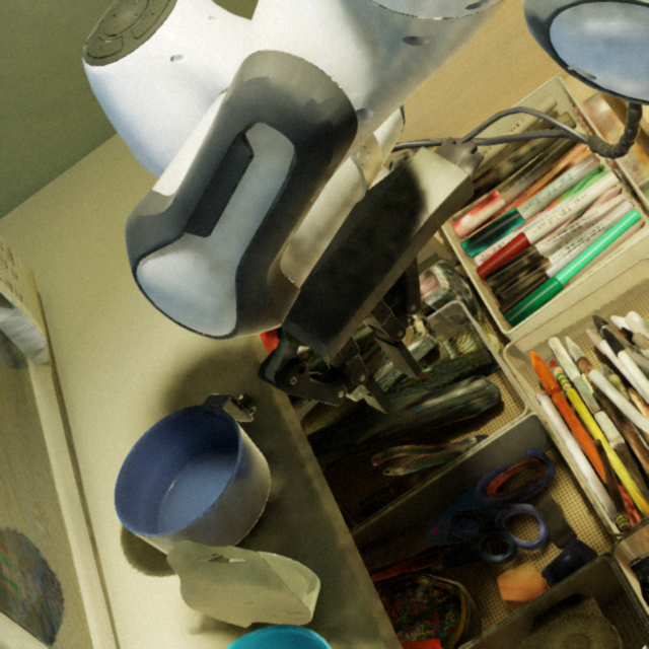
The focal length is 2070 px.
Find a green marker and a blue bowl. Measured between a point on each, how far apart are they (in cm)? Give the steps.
Green marker: at (572, 271), depth ≈ 166.3 cm
Blue bowl: at (165, 502), depth ≈ 150.8 cm
Gap across the image ≈ 36.0 cm
Depth gap = 166.3 − 150.8 = 15.5 cm
Total distance = √(gap across the image² + depth gap²) = √(36.0² + 15.5²) = 39.2 cm
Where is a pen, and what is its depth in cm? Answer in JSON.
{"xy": [626, 358], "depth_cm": 157.1}
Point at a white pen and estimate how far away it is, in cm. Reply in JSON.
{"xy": [600, 493], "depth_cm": 152.0}
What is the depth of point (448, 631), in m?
1.523
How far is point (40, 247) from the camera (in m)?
1.782
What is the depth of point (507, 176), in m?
1.770
